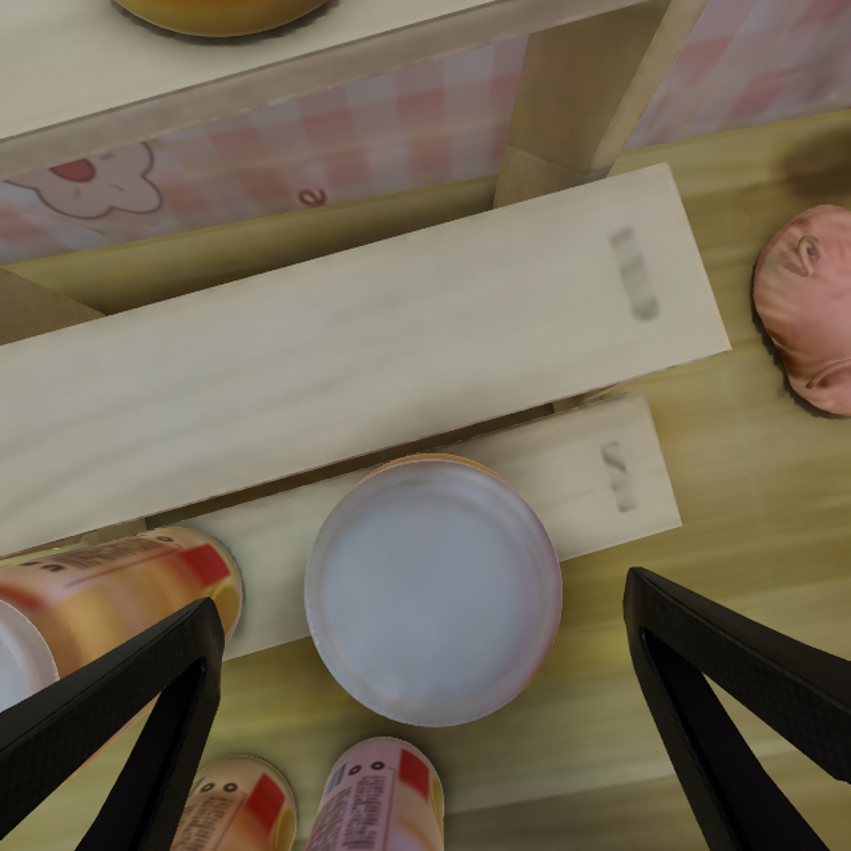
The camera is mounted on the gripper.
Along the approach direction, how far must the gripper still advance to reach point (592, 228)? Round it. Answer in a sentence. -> Point (592, 228) is 8 centimetres ahead.
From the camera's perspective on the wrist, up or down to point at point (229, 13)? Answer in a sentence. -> Nudge it up.
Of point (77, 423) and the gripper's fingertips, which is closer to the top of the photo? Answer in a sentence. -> Point (77, 423) is closer to the top edge than the gripper's fingertips.
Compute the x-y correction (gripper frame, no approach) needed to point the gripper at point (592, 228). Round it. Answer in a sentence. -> In the gripper's own frame, pointing the fingers straight at point (592, 228) calls for a shift of 6 centimetres right and 9 centimetres up.
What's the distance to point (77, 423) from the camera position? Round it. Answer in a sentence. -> It's about 13 centimetres away.
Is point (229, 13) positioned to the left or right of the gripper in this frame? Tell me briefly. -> Left, judging by the image.
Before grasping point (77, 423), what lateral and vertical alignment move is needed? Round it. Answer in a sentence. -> 11 centimetres left and 3 centimetres up should do it.
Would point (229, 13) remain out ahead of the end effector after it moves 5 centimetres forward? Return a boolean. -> False
